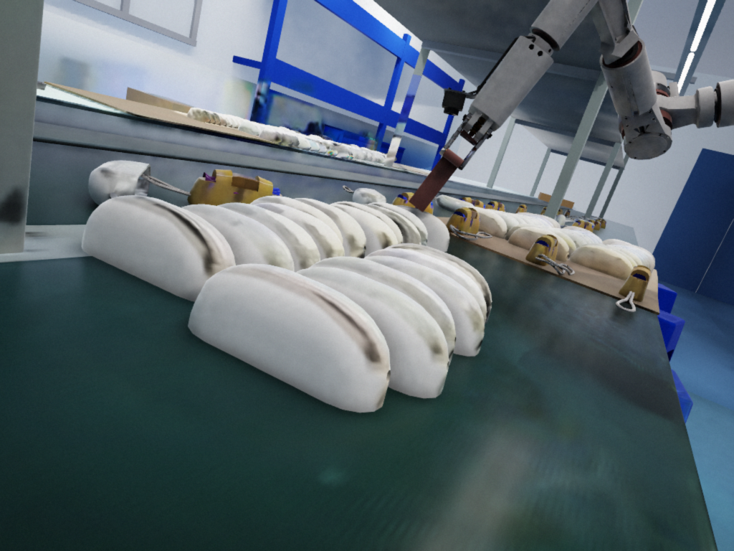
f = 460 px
> Which is the more distant of the spot at pixel column 263, row 258 and the spot at pixel column 615, row 494?
the spot at pixel column 263, row 258
> Could you estimate how far the spot at pixel column 674, row 378 is from the camera (inches)? Round it.
57 inches
> In this picture, how far from the camera is the spot at pixel column 649, row 338 (inches)? Round it.
17 inches
> distance the spot at pixel column 674, row 378 and the spot at pixel column 649, row 338
Measure in inches. Round it.
49 inches
> Quick one: the spot at pixel column 169, row 115 or the spot at pixel column 299, row 340, which is farther out from the camera?
the spot at pixel column 169, row 115
> Judging from the image, how far is the spot at pixel column 299, row 340 from the spot at pixel column 263, row 258 (inches)? Round it.
3 inches
> is the camera less than 10 inches away from the spot at pixel column 66, row 302
Reply YES or NO.
YES
